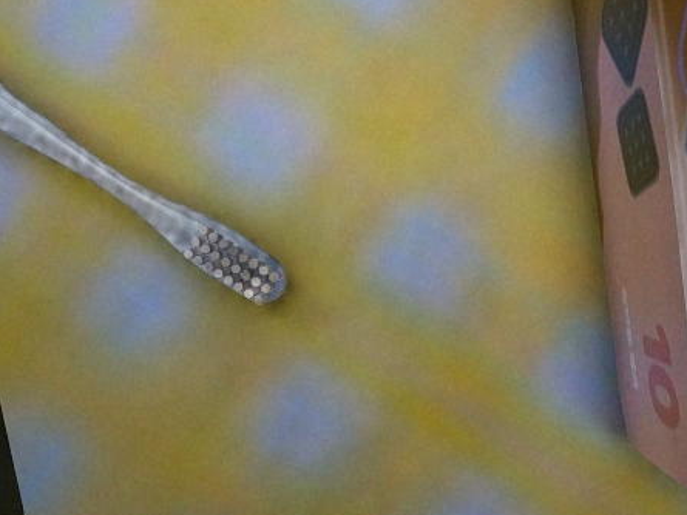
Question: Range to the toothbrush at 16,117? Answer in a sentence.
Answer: From the viewpoint of this photo, the toothbrush at 16,117 is 20.5 cm away.

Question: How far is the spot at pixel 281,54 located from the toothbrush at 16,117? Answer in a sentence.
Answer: The spot at pixel 281,54 and the toothbrush at 16,117 are 7.1 cm apart.

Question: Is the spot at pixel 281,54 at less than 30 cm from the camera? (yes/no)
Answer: yes

